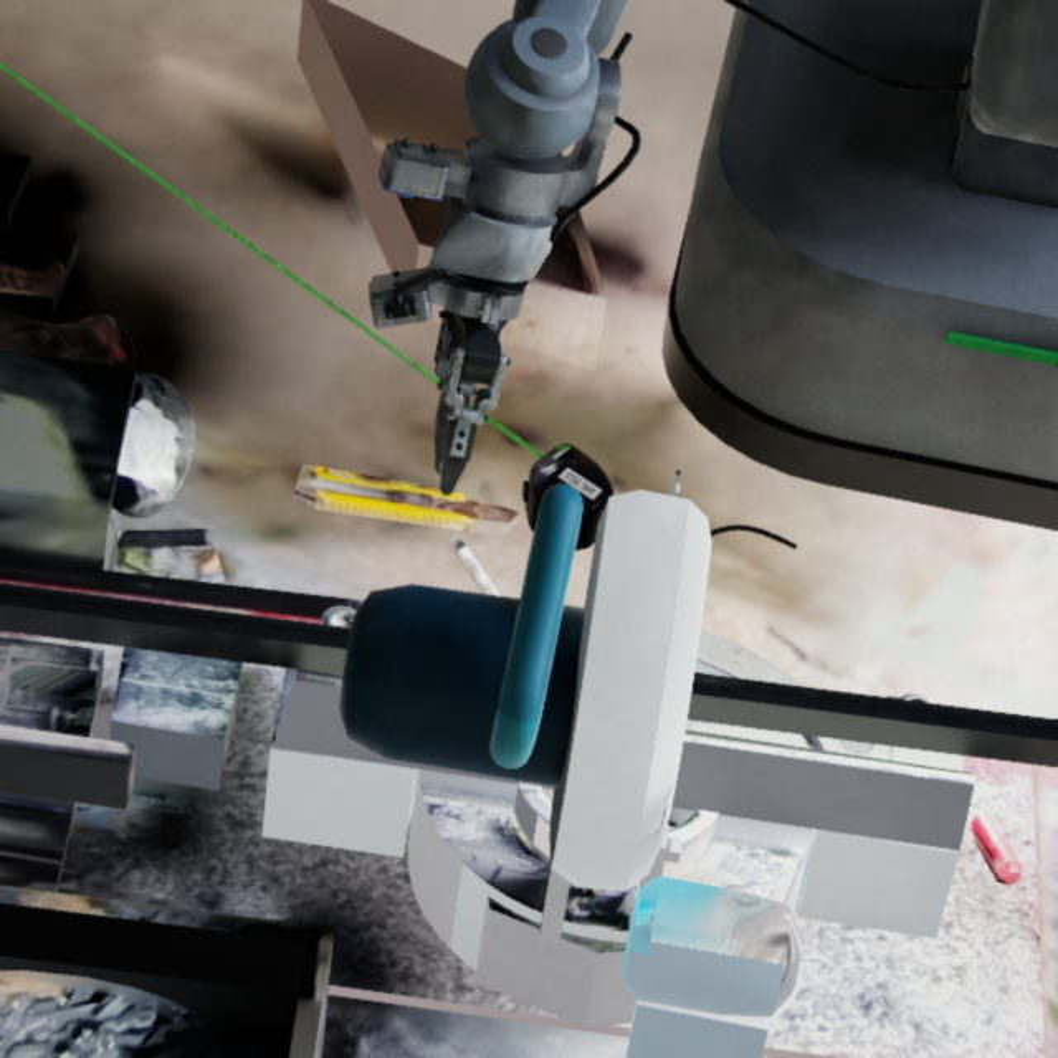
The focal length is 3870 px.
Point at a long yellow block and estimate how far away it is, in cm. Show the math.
Pixel: (395, 496)
Edges: (297, 483), (514, 524)
Size in the image = √((514 - 297)² + (524 - 483)²) = 221 px
Actual size ≈ 17.0 cm
Depth = focal length × actual size / size in the image = 3870 × 17.0 / 221 = 297.7 cm
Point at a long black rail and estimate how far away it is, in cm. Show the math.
Pixel: (812, 716)
Edges: (872, 743), (878, 696)
Size in the image = √((878 - 872)² + (743 - 696)²) = 47 px
Actual size ≈ 3.3 cm
Depth = focal length × actual size / size in the image = 3870 × 3.3 / 47 = 271.7 cm
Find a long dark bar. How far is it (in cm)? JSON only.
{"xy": [37, 757], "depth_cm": 266.9}
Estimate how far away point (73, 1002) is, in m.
2.43
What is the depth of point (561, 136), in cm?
267.4
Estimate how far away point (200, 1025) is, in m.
2.43
